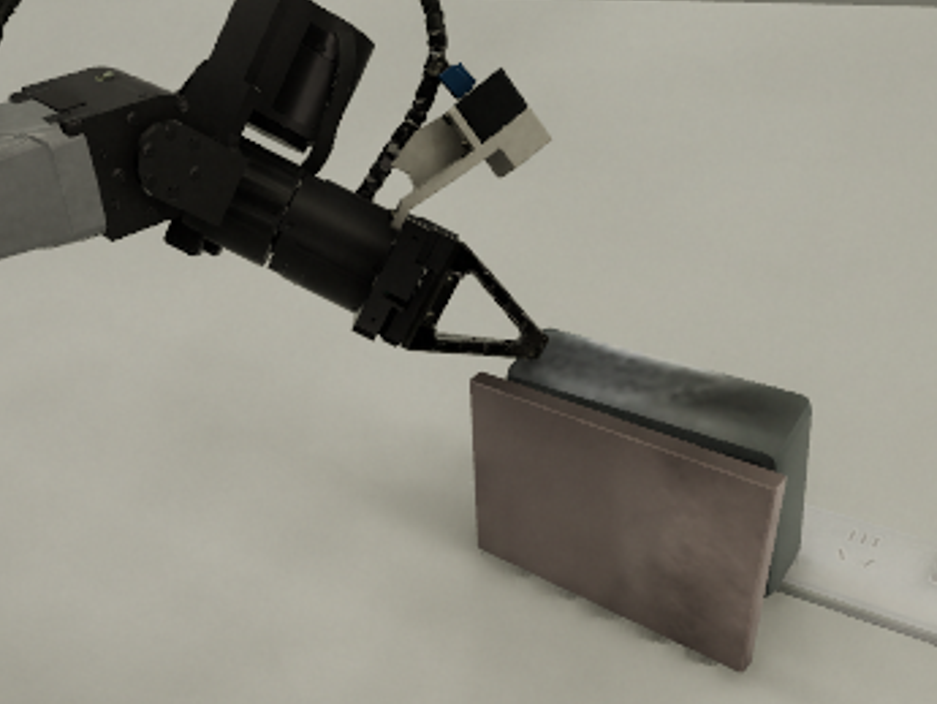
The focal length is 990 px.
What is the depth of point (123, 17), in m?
1.458
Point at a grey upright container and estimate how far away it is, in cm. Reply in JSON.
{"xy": [737, 403], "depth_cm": 49.3}
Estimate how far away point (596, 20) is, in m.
1.047
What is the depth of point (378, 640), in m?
0.619
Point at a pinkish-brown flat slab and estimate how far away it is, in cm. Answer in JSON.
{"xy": [688, 525], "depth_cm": 50.5}
